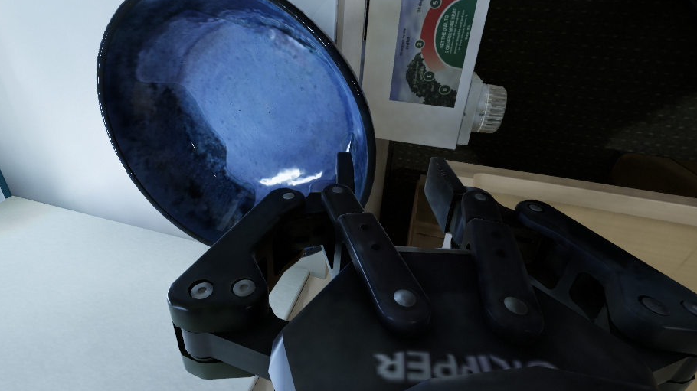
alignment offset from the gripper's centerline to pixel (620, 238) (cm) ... right: 23.4, down: 11.5
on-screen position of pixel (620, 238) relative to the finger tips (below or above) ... below
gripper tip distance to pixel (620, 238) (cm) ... 27.7
